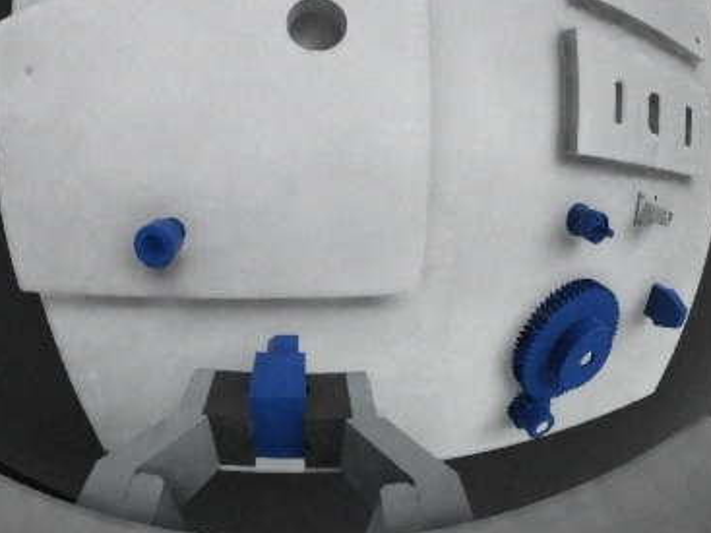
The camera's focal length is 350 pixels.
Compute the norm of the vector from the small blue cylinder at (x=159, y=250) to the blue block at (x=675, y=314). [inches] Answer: About 9.3in.
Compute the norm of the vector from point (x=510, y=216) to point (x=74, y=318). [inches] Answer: About 7.1in.
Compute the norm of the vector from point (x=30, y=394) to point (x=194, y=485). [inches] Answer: About 6.9in.
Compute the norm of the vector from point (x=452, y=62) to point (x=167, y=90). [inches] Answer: About 3.5in.
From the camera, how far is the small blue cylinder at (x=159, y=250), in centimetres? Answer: About 8.7cm.
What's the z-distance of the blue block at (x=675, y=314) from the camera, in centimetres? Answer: About 13.6cm.
